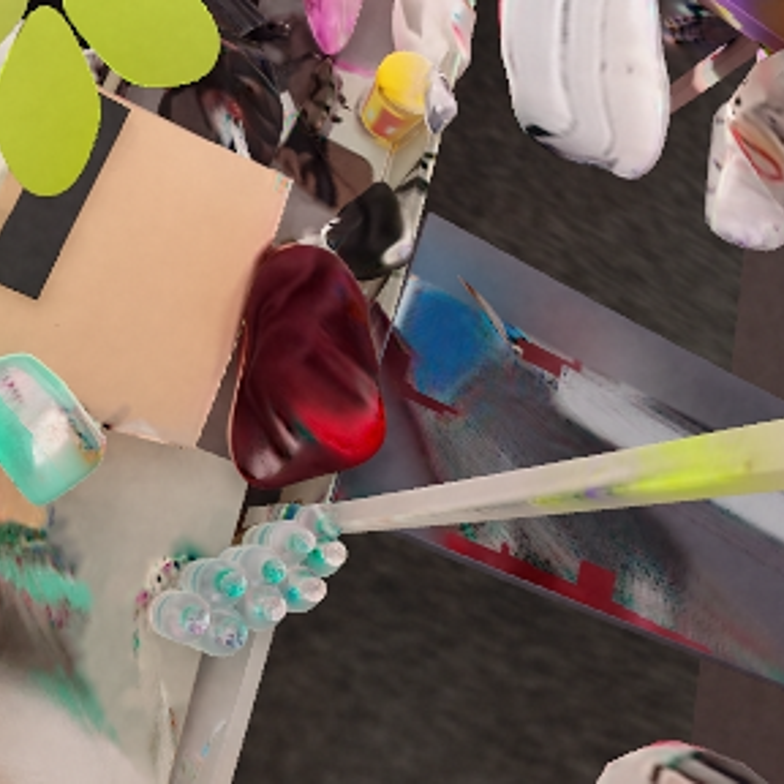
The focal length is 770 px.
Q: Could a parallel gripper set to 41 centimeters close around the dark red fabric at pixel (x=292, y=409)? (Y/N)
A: Y
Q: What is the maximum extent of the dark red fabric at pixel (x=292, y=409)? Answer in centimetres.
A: 37
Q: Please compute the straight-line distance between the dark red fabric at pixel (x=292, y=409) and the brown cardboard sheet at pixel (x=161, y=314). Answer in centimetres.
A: 24
